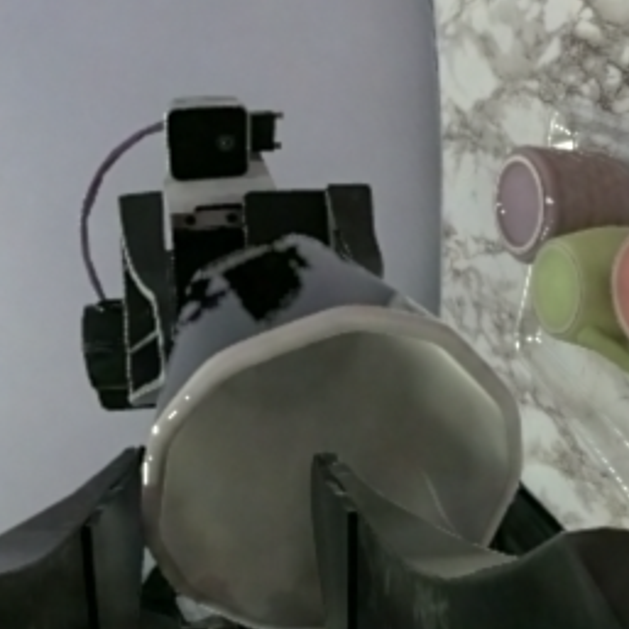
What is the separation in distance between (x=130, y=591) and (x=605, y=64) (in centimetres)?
46.4

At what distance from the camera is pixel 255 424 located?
0.20 m

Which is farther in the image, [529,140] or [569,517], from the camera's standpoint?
[529,140]

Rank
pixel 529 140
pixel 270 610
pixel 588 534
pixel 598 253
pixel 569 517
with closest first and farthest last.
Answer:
pixel 588 534 < pixel 270 610 < pixel 598 253 < pixel 569 517 < pixel 529 140

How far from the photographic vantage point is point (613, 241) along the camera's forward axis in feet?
1.01

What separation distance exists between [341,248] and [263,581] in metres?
0.15

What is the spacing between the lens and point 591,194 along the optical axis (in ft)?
1.16

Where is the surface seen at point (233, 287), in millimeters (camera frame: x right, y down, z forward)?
(-19, -7, 139)

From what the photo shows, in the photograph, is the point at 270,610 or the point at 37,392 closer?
the point at 270,610

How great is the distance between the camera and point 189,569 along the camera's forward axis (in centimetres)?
11.8

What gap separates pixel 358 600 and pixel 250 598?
4.2cm

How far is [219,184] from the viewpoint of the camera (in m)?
0.30

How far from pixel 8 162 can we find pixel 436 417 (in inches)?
28.40

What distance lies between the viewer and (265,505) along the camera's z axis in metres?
0.16

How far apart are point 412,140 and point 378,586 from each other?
0.75 m

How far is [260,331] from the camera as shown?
10.2 cm

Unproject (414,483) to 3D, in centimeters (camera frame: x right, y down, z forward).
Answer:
(2.9, 4.6, 15.5)

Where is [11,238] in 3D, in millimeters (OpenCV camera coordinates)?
(-397, -119, 703)

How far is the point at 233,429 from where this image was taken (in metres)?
0.19

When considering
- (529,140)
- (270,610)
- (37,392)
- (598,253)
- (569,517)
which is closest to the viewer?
(270,610)

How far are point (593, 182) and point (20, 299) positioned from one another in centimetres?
68.6

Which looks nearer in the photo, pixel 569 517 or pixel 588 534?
pixel 588 534

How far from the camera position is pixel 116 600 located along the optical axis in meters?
0.10
